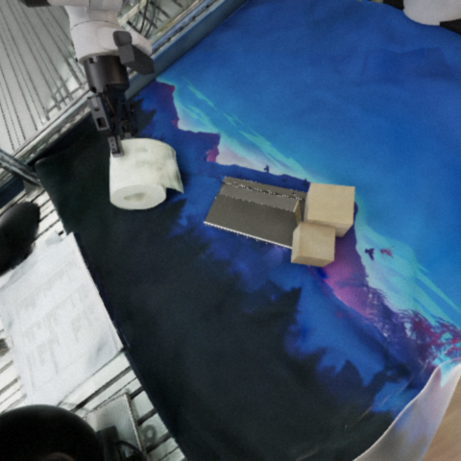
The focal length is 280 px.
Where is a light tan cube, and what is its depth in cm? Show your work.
Position in the image: (321, 251)
Edges: (293, 242), (334, 246)
Apparent span = √((334 - 293)² + (246 - 242)²) = 41 px
Real span ≈ 5.8 cm
Depth = focal length × real span / apparent span = 280 × 5.8 / 41 = 39.6 cm
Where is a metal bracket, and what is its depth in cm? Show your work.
Position in the image: (262, 206)
Edges: (248, 238), (264, 184)
Apparent span = √((264 - 248)² + (238 - 184)²) = 56 px
Real span ≈ 10.0 cm
Depth = focal length × real span / apparent span = 280 × 10.0 / 56 = 50.0 cm
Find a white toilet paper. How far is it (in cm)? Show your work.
Position in the image: (140, 169)
Edges: (109, 173), (179, 173)
Apparent span = 179 - 109 = 70 px
Real span ≈ 13.5 cm
Depth = focal length × real span / apparent span = 280 × 13.5 / 70 = 54.0 cm
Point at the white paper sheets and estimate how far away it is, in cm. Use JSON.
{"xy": [60, 281], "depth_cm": 60.4}
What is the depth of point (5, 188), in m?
0.745
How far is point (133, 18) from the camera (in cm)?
75.2
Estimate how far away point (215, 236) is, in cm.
51.7
